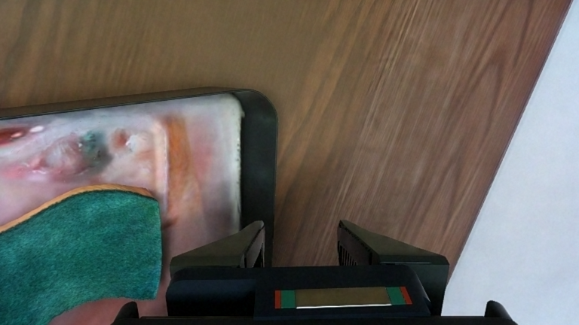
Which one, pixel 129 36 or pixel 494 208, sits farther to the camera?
pixel 494 208

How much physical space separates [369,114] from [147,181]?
194 mm

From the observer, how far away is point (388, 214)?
42.7cm

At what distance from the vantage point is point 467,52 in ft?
1.340

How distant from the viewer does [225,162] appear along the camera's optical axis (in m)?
0.270

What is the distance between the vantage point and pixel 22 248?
0.204 m

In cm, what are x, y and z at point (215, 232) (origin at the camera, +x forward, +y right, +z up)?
(28.7, -5.0, -4.8)

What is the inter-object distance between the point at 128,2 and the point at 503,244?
0.499 m

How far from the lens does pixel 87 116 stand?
20.9 cm

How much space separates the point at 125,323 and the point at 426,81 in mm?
348

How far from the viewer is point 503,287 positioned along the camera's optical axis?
51.9 centimetres

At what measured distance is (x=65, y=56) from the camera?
0.208 m

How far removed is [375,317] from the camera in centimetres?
10.3

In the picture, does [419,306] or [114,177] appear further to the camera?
[114,177]

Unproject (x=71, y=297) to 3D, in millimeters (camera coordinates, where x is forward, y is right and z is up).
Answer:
(227, -117, -72)

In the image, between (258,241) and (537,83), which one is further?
(537,83)

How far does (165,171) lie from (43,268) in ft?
0.256

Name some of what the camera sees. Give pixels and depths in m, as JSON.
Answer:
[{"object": "green sponge", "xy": [71, 243], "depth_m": 0.216}]
